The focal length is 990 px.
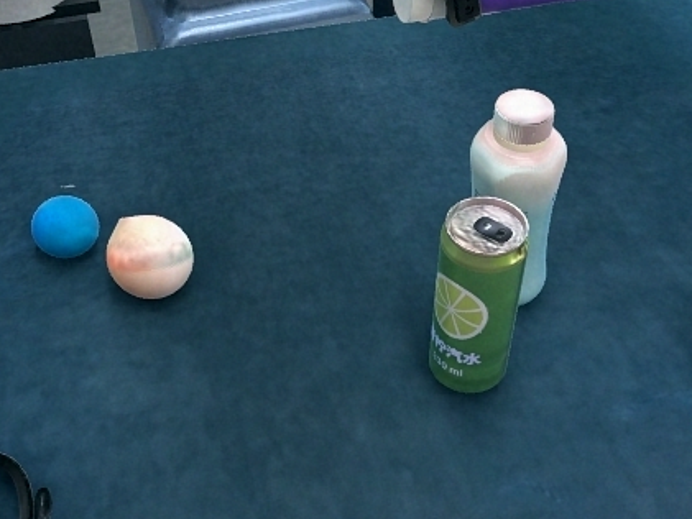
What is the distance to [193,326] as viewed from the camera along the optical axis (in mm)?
748

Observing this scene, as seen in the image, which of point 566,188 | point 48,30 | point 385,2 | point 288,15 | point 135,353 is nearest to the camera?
point 135,353

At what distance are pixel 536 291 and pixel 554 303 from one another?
0.89 inches

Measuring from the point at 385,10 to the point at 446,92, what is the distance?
0.34 metres

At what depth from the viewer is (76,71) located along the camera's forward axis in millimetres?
979

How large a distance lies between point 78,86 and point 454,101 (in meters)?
0.36

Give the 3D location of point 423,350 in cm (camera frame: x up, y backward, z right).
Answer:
(-6.7, -72.9, 5.7)

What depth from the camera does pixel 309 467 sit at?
0.66 metres

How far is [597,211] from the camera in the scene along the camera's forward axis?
2.739 feet

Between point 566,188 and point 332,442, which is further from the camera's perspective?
point 566,188

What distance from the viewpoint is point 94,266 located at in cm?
79.2

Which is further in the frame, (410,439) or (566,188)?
(566,188)

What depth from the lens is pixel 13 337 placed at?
0.74m

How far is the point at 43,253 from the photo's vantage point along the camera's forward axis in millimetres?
802

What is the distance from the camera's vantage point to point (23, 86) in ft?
3.15

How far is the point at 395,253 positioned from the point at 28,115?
0.38m

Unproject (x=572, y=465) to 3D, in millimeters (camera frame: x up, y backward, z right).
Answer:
(-139, -658, 152)
